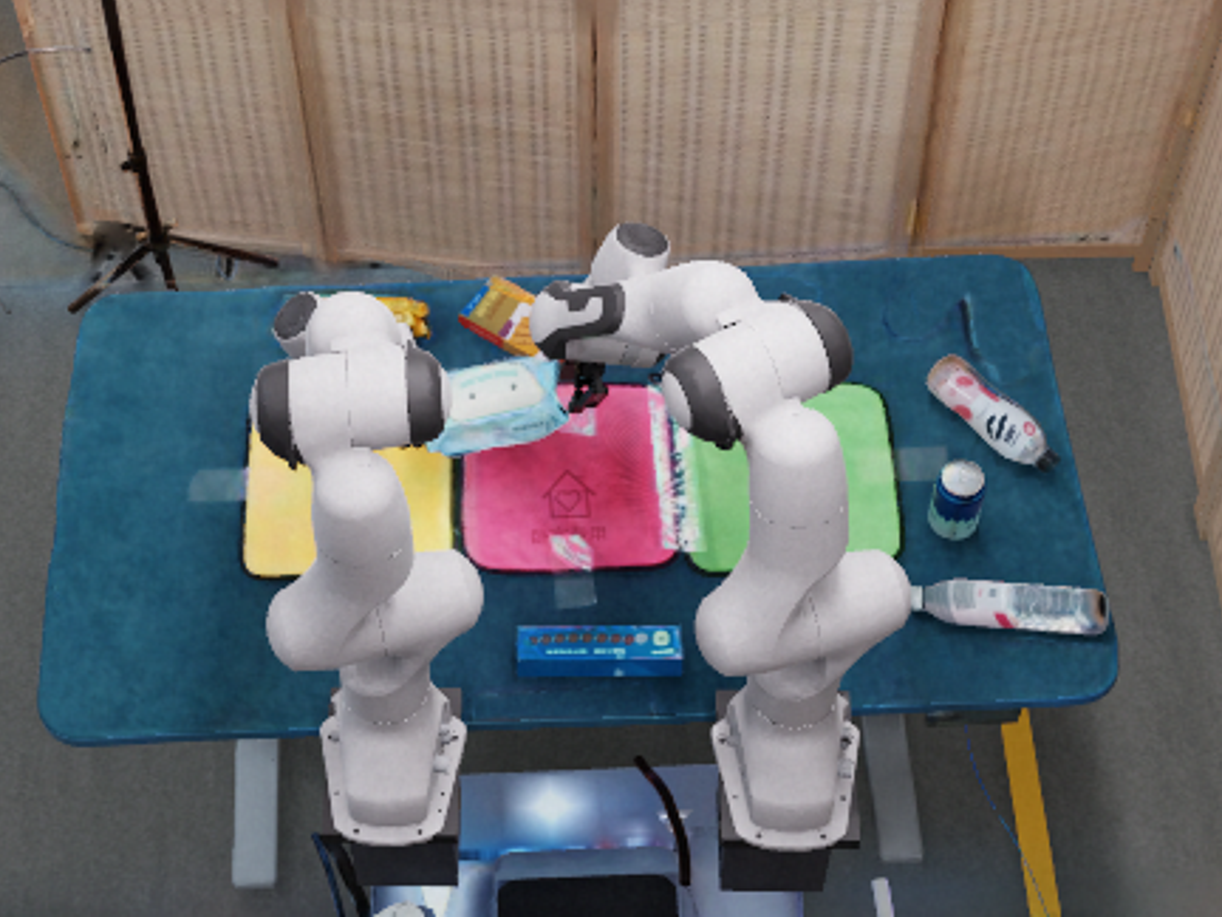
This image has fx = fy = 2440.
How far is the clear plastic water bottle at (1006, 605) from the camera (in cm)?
307.9
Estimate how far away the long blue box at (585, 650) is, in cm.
315.9
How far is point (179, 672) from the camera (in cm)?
322.9
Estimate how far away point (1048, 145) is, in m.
4.12
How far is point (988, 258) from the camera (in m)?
3.56
